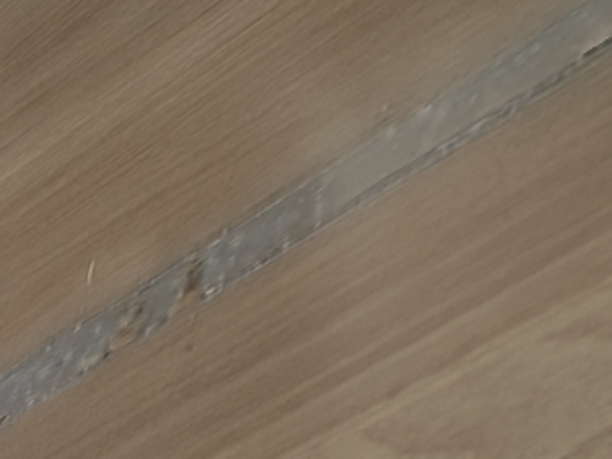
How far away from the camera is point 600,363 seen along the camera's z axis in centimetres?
41.2

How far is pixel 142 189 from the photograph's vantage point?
580 mm

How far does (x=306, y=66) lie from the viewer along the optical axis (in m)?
0.547

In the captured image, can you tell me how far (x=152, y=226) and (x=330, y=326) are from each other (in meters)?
0.102

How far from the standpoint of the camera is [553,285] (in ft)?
1.422

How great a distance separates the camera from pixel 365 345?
47.1 centimetres

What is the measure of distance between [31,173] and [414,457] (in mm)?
242

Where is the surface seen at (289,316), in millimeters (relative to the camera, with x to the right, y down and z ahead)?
(-4, 24, 498)

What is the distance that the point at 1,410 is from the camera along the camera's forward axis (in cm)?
58.0

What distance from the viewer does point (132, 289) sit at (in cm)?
55.8

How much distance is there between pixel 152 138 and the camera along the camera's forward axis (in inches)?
23.22

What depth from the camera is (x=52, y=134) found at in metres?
0.638

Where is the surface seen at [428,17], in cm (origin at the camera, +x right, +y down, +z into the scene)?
(3.4, -5.9, 51.6)

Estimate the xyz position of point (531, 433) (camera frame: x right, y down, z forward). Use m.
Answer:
(0.051, 0.046, 0.417)
